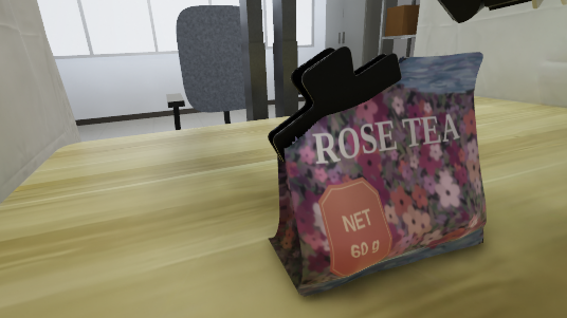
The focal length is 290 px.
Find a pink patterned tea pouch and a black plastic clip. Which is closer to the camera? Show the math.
Pink patterned tea pouch: at (400, 165), depth ≈ 20.1 cm
Black plastic clip: at (329, 95), depth ≈ 17.9 cm
Compare the depths: 17.9 < 20.1
Closer: black plastic clip
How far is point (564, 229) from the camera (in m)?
0.242
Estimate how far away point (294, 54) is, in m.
0.803
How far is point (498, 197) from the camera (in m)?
0.296
